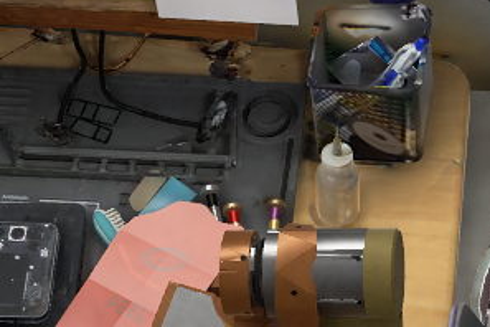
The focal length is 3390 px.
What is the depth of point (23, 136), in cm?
234.7
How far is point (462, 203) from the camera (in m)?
2.391
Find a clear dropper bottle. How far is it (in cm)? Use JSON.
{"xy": [342, 212], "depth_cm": 228.5}
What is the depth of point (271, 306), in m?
1.824
